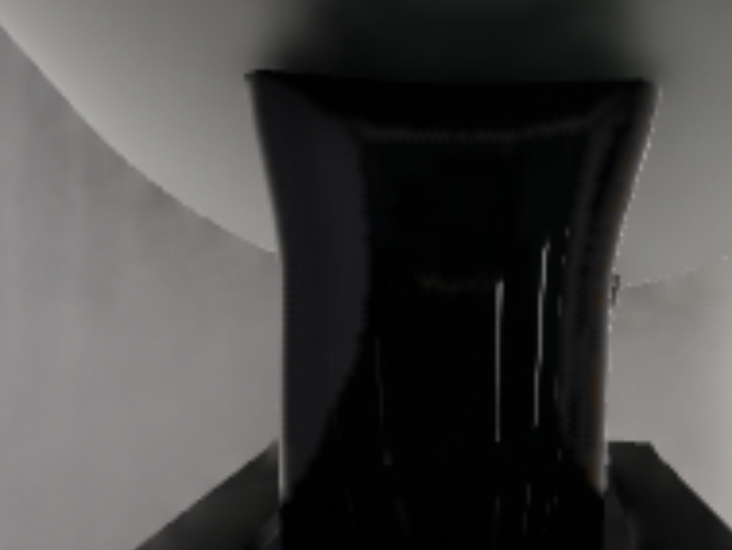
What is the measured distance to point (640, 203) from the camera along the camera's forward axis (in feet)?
0.408

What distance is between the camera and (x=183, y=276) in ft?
0.572

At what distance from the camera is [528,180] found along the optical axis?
0.303 feet

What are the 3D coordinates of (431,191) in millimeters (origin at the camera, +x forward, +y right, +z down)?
(93, 3, -4)

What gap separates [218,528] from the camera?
10.3 cm

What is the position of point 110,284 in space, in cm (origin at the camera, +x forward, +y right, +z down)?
(17.5, -2.2, 0.1)

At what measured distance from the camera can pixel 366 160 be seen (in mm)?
93

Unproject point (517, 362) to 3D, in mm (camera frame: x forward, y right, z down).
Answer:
(93, 7, 4)

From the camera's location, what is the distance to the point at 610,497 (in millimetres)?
110

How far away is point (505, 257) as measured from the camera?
0.092 metres

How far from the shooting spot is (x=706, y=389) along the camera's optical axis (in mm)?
169

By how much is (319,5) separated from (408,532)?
2.6 cm

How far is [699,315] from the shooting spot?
0.169 m
